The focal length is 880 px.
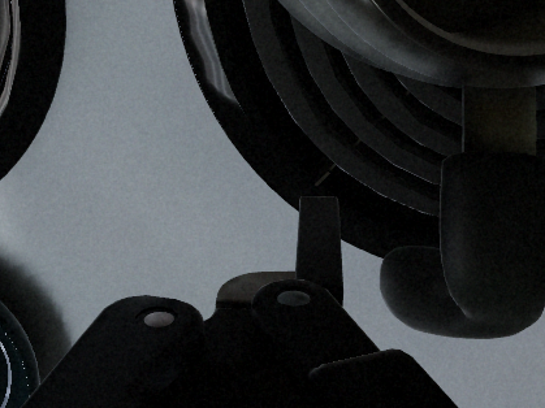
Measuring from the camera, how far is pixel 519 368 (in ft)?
1.180

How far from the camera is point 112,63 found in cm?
29.3

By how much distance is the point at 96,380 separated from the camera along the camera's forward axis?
0.105 metres

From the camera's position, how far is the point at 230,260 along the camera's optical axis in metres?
0.333

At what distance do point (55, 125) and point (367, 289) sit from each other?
13.1 centimetres

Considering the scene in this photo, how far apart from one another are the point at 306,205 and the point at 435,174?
0.154 metres

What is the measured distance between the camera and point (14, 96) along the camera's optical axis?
0.295 metres

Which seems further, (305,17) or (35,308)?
(35,308)

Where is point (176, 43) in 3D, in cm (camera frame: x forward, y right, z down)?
(29.0, -3.2, -5.3)

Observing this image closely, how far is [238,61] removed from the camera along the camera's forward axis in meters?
0.290

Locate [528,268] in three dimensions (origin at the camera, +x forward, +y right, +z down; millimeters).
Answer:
(187, 55, 14)

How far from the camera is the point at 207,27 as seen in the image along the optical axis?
282mm

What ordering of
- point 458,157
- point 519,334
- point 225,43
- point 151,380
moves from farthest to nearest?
point 519,334 → point 225,43 → point 458,157 → point 151,380

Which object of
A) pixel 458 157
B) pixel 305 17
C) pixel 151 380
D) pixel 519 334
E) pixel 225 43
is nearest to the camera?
pixel 151 380

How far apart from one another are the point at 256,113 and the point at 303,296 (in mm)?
180

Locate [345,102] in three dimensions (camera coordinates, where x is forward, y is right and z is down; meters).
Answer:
(0.290, 0.024, -0.034)

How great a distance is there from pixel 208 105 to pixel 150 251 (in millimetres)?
64

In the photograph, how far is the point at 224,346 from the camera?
0.399 ft

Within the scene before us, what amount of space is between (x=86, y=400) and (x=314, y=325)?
31mm

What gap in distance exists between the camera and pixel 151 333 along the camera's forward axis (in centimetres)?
11.4

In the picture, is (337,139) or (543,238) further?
(337,139)

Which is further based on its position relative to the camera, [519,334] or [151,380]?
[519,334]

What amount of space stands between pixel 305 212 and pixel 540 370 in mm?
239
